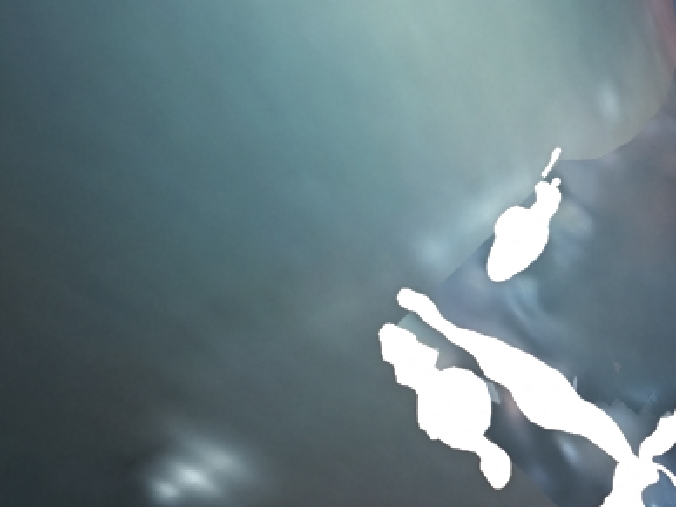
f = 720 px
The camera is separated from pixel (453, 396) by 81 mm.
Along the camera's viewing axis, pixel (635, 466) is 83 mm out.
Along the camera's viewing axis, pixel (523, 373) is 87 mm out.
The distance between the lens and pixel (493, 260) is 100 mm.
Pixel (553, 405) has a depth from the camera of 86 mm.
The direct distance between pixel (427, 371) and pixel (453, 396) works out to 5 mm.
From the lens, pixel (452, 377) is about 82 mm away.
